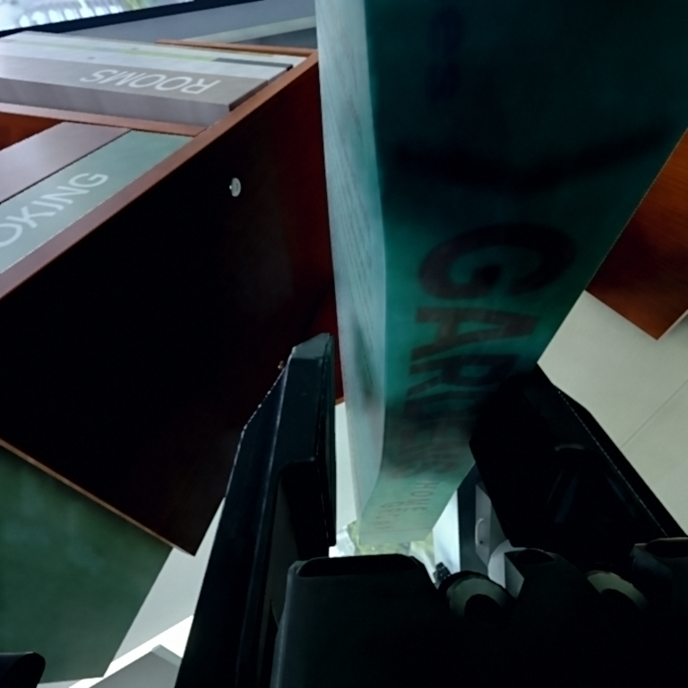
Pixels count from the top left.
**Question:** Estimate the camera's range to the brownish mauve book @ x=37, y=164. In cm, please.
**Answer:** It's roughly 12.7 cm from the lens.

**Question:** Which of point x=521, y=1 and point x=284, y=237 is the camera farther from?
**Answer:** I think point x=284, y=237.

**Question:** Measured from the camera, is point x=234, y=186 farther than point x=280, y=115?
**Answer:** no

